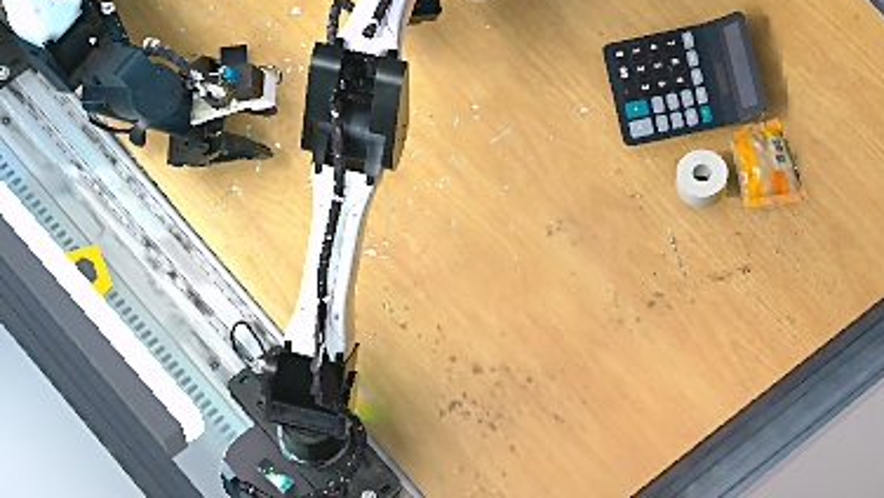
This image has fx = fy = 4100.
What does the black calculator at [708, 64] measure across?
A) 0.24 m
B) 0.37 m
C) 0.58 m
D) 0.15 m
=> D)
the white tape roll at [715, 163], width
A) 0.05 m
B) 0.08 m
=> A)
Please work out how wide the snack packet at [760, 172] is.
A) 0.10 m
B) 0.03 m
C) 0.06 m
D) 0.19 m
=> C)
Estimate the camera's range to the white tape roll at [715, 163].
A) 6.73 m
B) 1.61 m
C) 2.59 m
D) 4.18 m
=> D)
